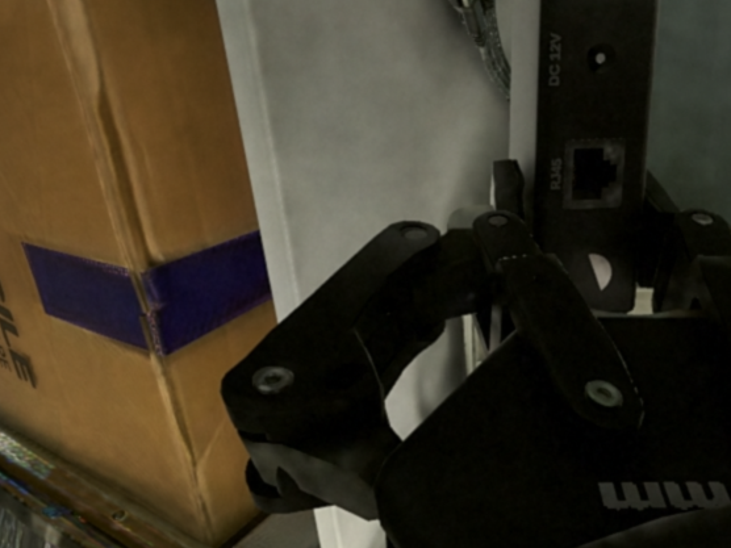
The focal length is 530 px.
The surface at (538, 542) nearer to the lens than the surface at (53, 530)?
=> Yes.
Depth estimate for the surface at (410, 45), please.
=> Maybe 26.0 cm.
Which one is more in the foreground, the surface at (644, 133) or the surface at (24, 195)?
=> The surface at (644, 133), I think.
